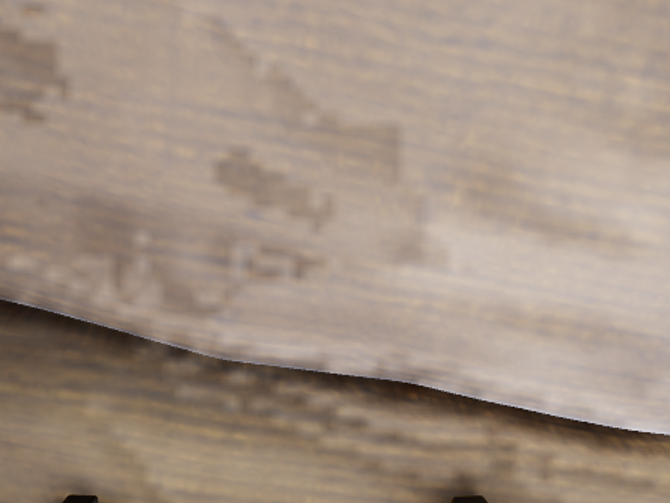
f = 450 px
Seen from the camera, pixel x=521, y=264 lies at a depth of 10cm.
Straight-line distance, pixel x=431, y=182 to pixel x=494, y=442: 7cm.
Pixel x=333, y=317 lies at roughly 10cm from the camera.
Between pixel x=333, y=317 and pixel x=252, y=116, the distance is 5cm.
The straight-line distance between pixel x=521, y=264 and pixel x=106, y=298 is 9cm.
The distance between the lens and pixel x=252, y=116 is 10cm.
